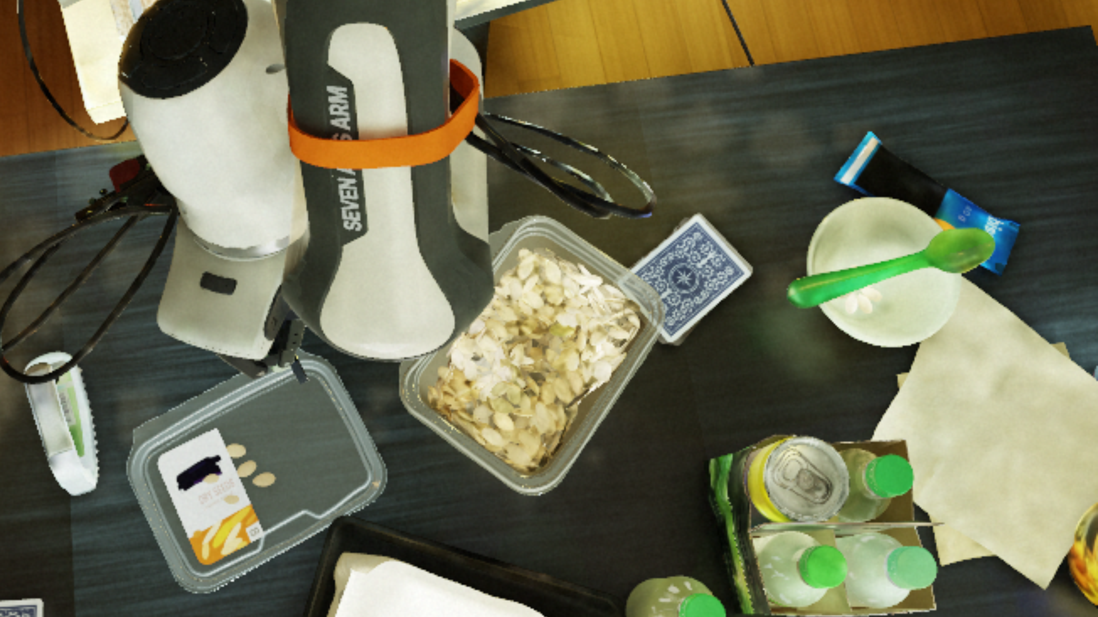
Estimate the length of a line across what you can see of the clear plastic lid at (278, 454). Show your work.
Real size ≈ 17.3 cm
Edge pixels: (148, 523), (357, 413)
Apparent size = √((357 − 148)² + (523 − 413)²) = 236 px
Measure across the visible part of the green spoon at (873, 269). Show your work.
Real size ≈ 16.0 cm
Edge pixels: (786, 289), (994, 242)
Apparent size = √((994 − 786)² + (289 − 242)²) = 213 px
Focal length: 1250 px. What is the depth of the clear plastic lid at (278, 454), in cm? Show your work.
Depth = focal length × real size / apparent size = 1250 × 17.3 / 236 = 91.6 cm
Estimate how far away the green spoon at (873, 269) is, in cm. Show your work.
Depth = focal length × real size / apparent size = 1250 × 16.0 / 213 = 93.9 cm
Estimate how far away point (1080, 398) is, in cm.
96.0
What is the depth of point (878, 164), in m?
1.014
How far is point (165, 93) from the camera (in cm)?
57.6
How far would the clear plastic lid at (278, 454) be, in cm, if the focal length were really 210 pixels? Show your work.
Depth = focal length × real size / apparent size = 210 × 17.3 / 236 = 15.4 cm
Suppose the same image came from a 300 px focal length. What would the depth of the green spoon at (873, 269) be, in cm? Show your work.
Depth = focal length × real size / apparent size = 300 × 16.0 / 213 = 22.5 cm
